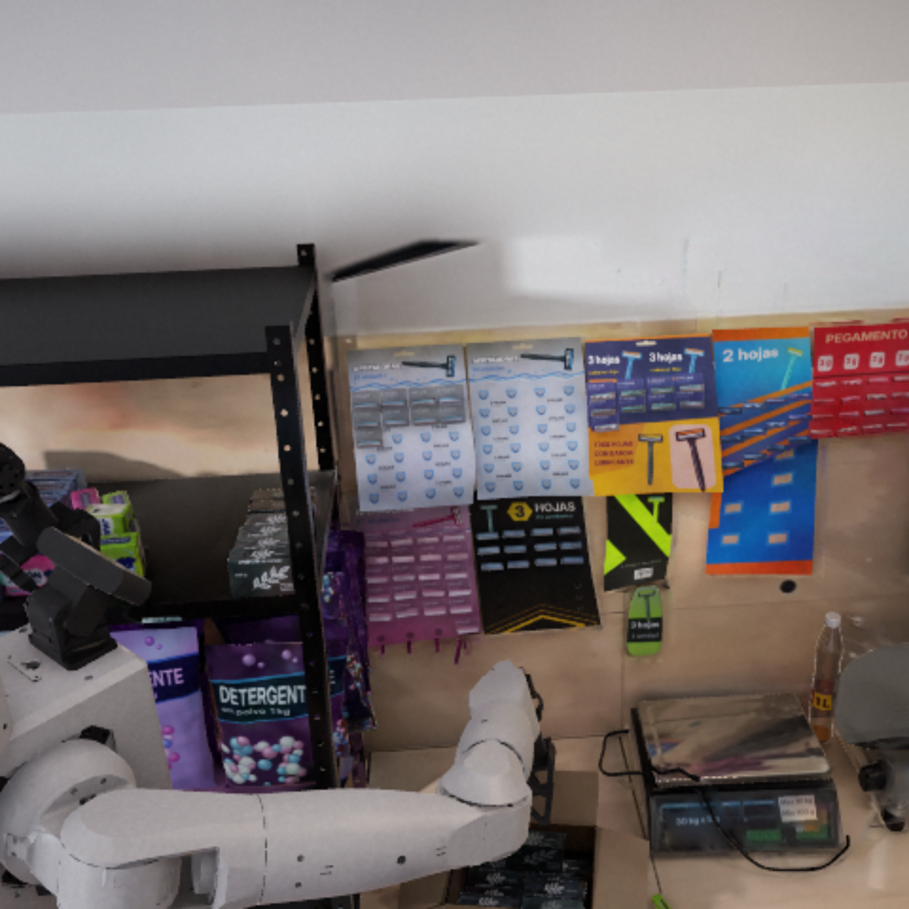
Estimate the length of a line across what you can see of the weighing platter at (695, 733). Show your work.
True size ≈ 33.2 cm
Edges: (646, 744), (815, 735)
Apparent size = √((815 - 646)² + (744 - 735)²) = 169 px
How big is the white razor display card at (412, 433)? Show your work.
True size ≈ 29.5 cm
Edges: (406, 346), (418, 507)
Apparent size = √((418 - 406)² + (507 - 346)²) = 161 px
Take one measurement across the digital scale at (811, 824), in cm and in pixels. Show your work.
True size ≈ 23.1 cm
Edges: (715, 818), (840, 812)
Apparent size = √((840 - 715)² + (818 - 812)²) = 125 px
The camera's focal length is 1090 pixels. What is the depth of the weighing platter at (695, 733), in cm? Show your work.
Depth = focal length · true size / apparent size = 1090 · 33.2 / 169 = 214.1 cm
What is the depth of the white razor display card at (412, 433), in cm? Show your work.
Depth = focal length · true size / apparent size = 1090 · 29.5 / 161 = 199.7 cm
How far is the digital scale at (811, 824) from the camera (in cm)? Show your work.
Depth = focal length · true size / apparent size = 1090 · 23.1 / 125 = 201.4 cm
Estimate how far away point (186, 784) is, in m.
1.77
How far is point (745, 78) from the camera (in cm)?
174.9
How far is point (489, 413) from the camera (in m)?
1.95
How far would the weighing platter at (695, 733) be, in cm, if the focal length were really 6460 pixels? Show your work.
Depth = focal length · true size / apparent size = 6460 · 33.2 / 169 = 1269.1 cm
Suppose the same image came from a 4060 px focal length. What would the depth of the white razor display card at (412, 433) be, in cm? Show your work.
Depth = focal length · true size / apparent size = 4060 · 29.5 / 161 = 743.9 cm
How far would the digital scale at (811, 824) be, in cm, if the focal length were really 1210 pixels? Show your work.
Depth = focal length · true size / apparent size = 1210 · 23.1 / 125 = 223.6 cm
